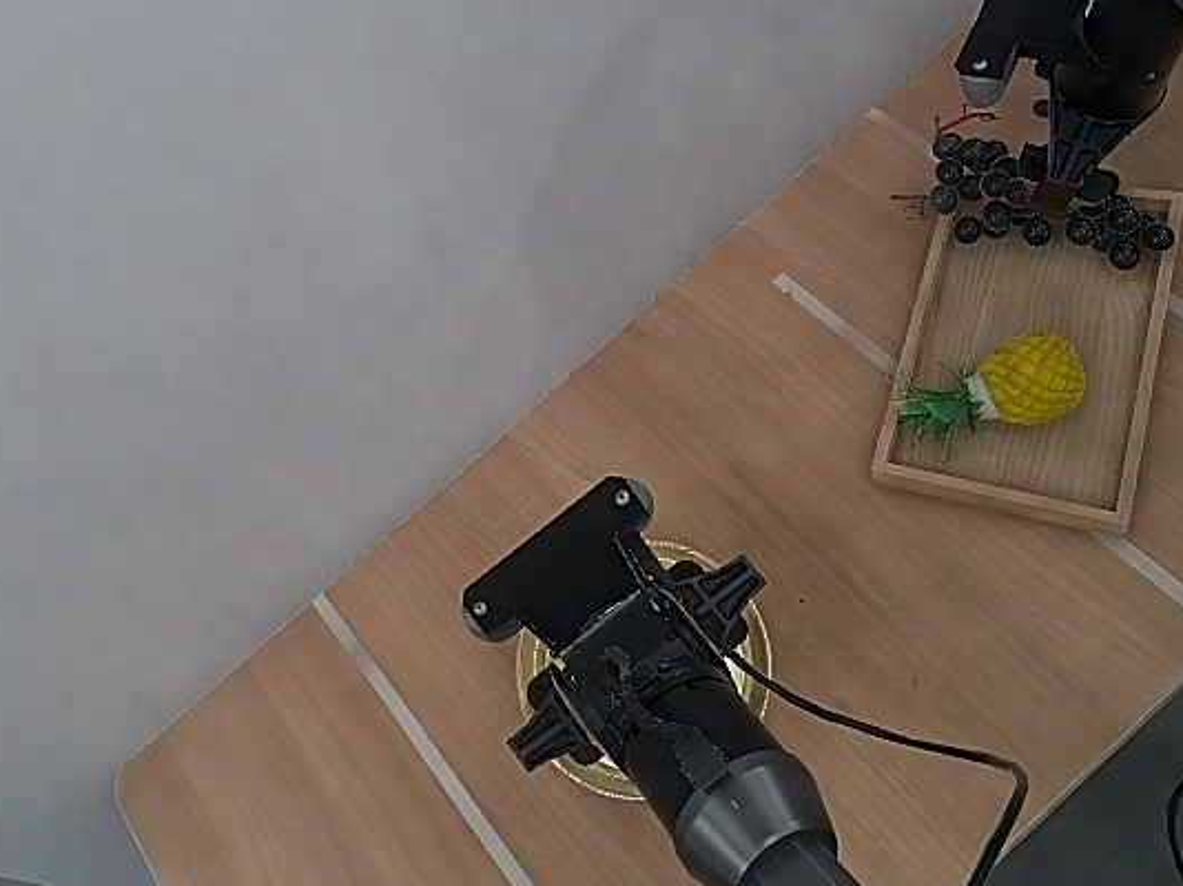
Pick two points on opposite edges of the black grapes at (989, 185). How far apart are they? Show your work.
Real size ≈ 9.9 cm
Edges: (932, 149), (1052, 226)
Apparent size = √((1052 - 932)² + (226 - 149)²) = 143 px
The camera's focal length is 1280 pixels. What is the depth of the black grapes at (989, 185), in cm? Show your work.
Distance from the camera = focal length · real size / apparent size = 1280 · 9.9 / 143 = 88.6 cm
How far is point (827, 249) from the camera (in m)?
1.026
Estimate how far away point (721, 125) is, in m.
0.967
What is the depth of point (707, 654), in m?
0.544
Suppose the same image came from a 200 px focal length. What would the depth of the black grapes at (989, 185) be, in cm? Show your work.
Distance from the camera = focal length · real size / apparent size = 200 · 9.9 / 143 = 13.8 cm
